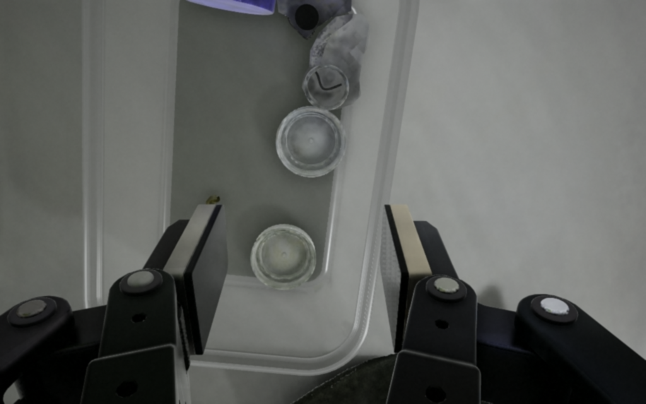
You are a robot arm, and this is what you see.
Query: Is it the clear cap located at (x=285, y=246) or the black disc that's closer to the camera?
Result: the black disc
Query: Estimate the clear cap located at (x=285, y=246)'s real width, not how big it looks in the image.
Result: 1.3 in
